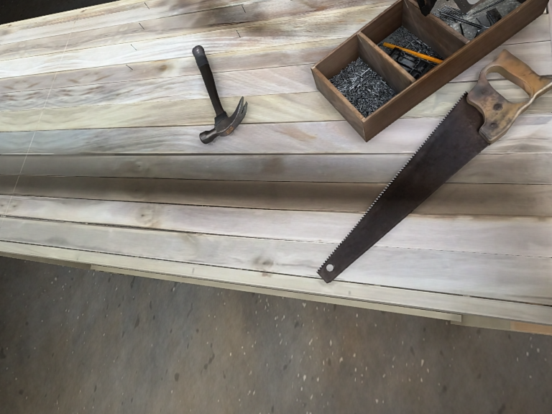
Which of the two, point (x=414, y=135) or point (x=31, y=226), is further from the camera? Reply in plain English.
My answer is point (x=31, y=226).

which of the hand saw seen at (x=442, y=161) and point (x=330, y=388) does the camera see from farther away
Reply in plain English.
That's point (x=330, y=388).

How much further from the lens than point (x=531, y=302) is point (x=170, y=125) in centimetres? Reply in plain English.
I'd say 33.2 centimetres.

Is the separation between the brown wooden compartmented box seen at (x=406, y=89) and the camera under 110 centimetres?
Yes

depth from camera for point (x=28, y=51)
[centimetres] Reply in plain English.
Somewhere near 111.5 centimetres.

